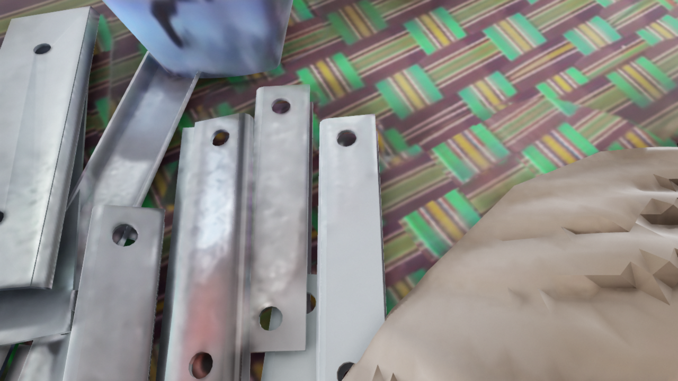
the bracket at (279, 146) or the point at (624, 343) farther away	the bracket at (279, 146)
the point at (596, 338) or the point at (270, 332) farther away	the point at (270, 332)
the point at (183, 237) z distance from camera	9.3 inches
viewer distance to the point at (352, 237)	9.3 inches
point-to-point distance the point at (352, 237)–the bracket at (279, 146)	2.5 inches
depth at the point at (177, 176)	10.2 inches
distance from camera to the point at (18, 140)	9.6 inches
